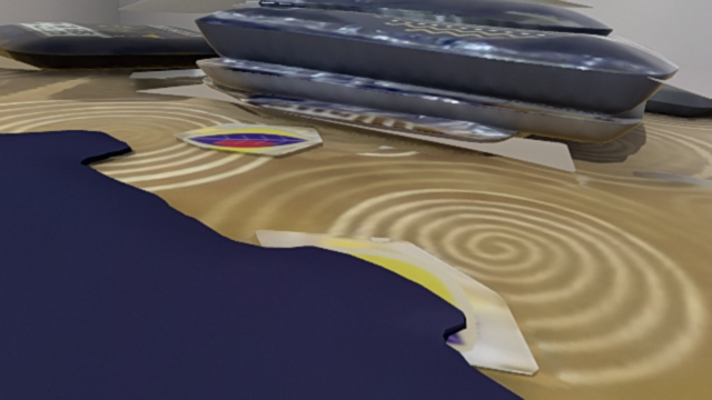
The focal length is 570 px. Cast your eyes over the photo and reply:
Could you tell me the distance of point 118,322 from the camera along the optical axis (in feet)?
0.372

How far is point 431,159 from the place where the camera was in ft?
0.909

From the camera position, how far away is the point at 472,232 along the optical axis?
19.2 cm

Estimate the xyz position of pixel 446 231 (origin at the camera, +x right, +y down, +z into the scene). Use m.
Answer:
(0.030, 0.011, 0.191)

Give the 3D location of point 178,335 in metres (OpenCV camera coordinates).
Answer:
(-0.034, 0.026, 0.111)

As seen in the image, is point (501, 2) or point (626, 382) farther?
point (501, 2)

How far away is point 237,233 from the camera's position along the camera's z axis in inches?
6.96

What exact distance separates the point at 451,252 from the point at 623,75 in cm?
12.6

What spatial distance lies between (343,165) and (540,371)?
15.2 centimetres

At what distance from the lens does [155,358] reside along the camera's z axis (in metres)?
0.104

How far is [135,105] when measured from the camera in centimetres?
34.3

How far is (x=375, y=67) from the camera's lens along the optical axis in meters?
0.297

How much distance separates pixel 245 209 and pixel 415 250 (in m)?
0.063

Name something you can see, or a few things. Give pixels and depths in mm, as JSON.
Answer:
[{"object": "leaf design sticker", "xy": [208, 137], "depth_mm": 276}]

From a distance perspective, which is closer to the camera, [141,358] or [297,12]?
[141,358]

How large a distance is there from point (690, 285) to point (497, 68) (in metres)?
0.134

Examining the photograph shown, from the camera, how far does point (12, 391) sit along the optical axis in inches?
3.65

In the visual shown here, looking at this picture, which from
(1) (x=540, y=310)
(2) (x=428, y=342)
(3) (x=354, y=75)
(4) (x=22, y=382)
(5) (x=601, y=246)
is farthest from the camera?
(3) (x=354, y=75)
